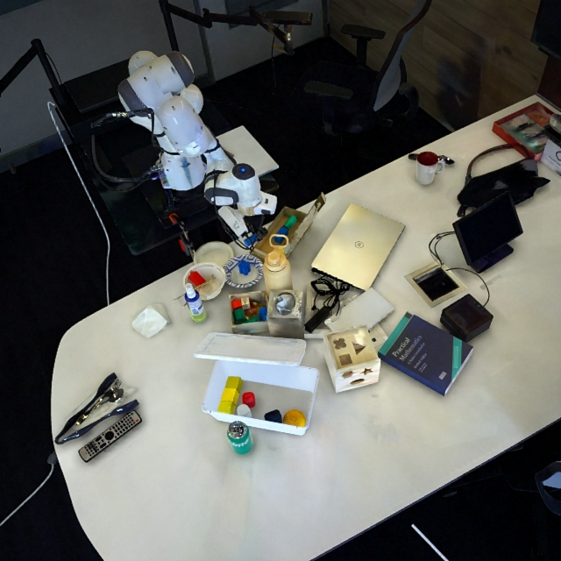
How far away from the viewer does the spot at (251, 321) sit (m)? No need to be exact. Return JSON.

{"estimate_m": 2.0}

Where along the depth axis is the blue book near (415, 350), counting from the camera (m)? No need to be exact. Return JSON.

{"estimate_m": 1.9}

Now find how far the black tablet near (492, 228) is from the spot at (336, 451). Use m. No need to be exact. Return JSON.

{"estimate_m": 0.9}

